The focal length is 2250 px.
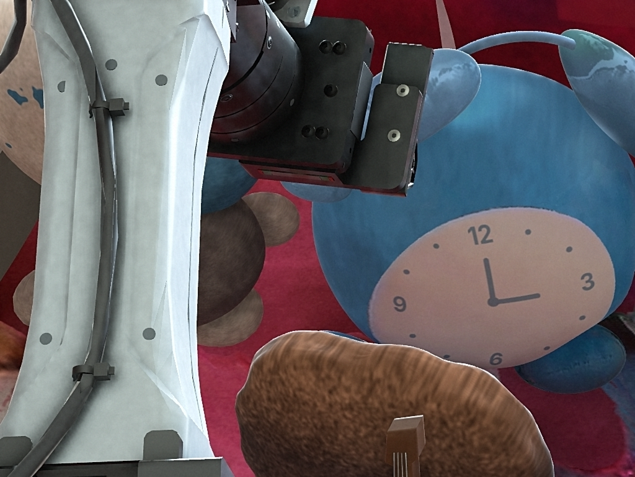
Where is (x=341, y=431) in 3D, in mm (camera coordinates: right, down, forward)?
(12, 95, 1114)

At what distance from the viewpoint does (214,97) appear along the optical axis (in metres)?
0.790

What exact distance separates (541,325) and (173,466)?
60.6cm

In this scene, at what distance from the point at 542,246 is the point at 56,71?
21.06 inches

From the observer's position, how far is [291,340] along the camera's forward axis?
1121 millimetres

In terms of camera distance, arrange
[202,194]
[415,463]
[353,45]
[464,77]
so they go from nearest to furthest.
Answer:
[353,45] → [415,463] → [464,77] → [202,194]

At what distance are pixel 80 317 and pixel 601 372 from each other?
0.648 metres

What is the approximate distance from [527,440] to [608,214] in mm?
214

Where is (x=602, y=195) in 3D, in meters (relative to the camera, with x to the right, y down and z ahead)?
(0.160, -0.024, 1.263)

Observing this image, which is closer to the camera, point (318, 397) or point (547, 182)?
point (318, 397)

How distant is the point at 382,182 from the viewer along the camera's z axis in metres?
0.945

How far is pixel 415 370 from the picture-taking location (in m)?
1.088

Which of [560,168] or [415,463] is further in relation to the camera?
[560,168]

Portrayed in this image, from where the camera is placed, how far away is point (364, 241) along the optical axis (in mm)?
1250

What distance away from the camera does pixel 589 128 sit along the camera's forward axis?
127.1cm

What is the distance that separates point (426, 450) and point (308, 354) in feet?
0.244

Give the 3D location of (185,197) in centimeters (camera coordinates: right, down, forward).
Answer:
(-4.4, -1.4, 75.1)

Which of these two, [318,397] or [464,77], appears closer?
[318,397]

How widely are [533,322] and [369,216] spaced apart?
11.2 centimetres

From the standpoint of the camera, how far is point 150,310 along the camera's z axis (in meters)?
0.717

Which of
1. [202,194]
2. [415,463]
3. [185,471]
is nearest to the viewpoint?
[185,471]

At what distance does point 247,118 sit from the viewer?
0.922 m

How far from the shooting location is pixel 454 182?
1.237 metres
